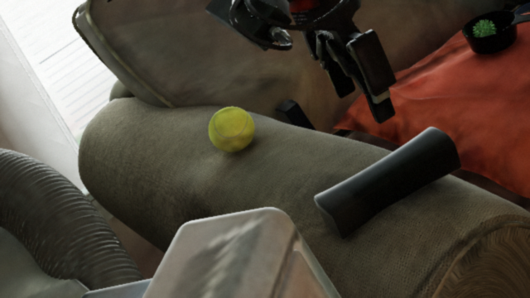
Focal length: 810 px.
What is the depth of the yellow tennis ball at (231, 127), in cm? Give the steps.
Physical size ~ 6.3 cm
Opposite edges: (231, 106), (231, 152)
Size in pixels = 152 - 106 = 46 px
Depth = focal length * physical size / size in pixels = 810 * 6.3 / 46 = 110.9 cm
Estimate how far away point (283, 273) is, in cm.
71.8
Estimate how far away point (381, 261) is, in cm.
85.8
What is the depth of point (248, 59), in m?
1.393
